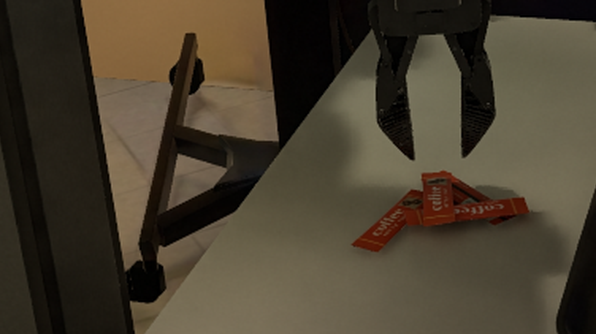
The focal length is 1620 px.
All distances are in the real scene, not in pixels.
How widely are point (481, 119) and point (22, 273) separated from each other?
1.574 ft

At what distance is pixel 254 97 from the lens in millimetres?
3187

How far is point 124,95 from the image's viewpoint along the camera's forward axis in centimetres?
324.5

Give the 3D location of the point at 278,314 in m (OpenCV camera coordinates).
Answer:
(-0.015, 0.111, 1.228)

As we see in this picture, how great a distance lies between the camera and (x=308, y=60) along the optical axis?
2.584 metres

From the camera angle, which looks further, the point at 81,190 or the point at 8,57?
the point at 81,190

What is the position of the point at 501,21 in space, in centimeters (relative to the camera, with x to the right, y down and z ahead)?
(20.6, -14.8, 165.2)

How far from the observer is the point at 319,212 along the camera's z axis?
1.353 metres

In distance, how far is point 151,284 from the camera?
8.362ft

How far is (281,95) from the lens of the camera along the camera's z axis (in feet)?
8.642

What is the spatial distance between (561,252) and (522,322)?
9.9 centimetres

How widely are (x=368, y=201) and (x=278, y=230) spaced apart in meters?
0.083

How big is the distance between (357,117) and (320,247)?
22.3 cm

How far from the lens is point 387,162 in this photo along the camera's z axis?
1418mm

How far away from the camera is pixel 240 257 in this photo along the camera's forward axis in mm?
1303
